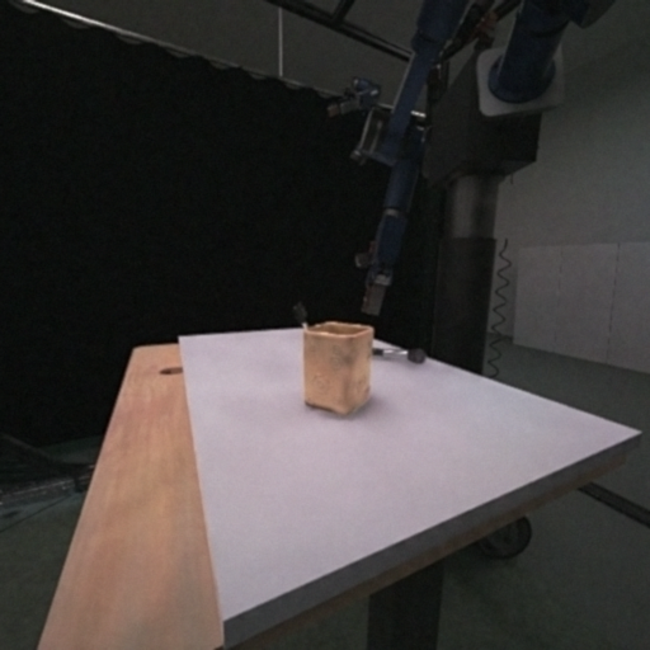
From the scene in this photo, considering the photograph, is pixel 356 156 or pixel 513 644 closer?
pixel 513 644

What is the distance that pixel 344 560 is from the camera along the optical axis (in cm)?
21.5

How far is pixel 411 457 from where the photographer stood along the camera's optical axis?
33.5 centimetres

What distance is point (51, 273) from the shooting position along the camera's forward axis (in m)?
1.458

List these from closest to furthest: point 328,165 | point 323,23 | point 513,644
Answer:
point 513,644 → point 323,23 → point 328,165

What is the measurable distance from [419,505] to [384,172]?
2.184 m

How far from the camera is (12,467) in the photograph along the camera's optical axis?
4.578 feet

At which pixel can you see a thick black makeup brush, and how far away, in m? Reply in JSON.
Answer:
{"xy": [418, 359], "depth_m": 0.672}

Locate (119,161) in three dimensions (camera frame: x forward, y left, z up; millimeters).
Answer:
(1494, 952, 758)

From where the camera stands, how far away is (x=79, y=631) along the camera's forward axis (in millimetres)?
187

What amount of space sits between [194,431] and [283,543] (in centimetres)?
20.0

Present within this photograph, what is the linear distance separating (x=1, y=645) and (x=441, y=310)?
1378 mm

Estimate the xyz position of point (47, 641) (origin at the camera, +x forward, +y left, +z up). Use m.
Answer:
(0.182, 0.157, -0.179)

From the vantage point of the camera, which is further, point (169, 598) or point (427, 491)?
point (427, 491)

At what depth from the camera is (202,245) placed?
5.609ft

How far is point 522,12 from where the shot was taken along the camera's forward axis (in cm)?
56.4

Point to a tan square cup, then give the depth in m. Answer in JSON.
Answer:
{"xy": [351, 362], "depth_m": 0.407}

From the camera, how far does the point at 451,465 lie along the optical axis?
0.323 m

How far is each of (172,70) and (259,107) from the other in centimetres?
43.5
